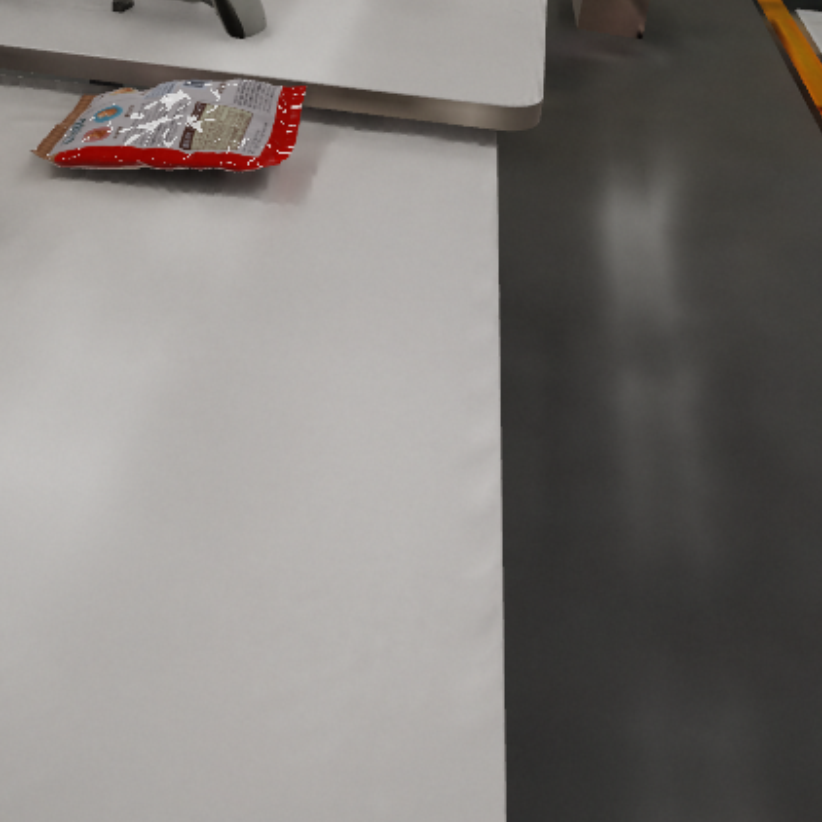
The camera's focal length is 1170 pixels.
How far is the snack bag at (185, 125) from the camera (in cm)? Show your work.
Actual size: about 21.7 cm
Edge pixels: (54, 125), (298, 125)
Size in pixels = 298 - 54 = 244 px
Distance = focal length * actual size / size in pixels = 1170 * 21.7 / 244 = 104.1 cm
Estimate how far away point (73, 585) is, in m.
0.578
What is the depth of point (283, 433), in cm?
69.9
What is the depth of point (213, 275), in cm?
85.9
